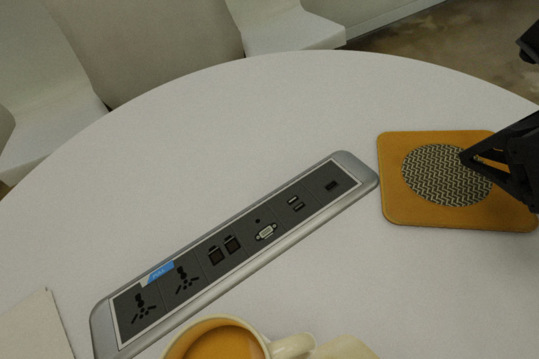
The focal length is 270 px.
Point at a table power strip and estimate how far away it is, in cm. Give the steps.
Position in the image: (174, 292)
Opposite edges: (92, 345), (359, 159)
Span in pixels = sqrt((359 - 92)^2 + (345 - 159)^2) = 325 px
Actual span ≈ 37.9 cm
Distance from the camera = focal length * actual span / span in pixels = 270 * 37.9 / 325 = 31.5 cm
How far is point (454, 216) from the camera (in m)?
0.301
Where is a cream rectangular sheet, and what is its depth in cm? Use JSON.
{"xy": [39, 306], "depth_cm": 32.6}
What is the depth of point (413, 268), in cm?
28.0
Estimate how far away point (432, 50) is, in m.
1.722
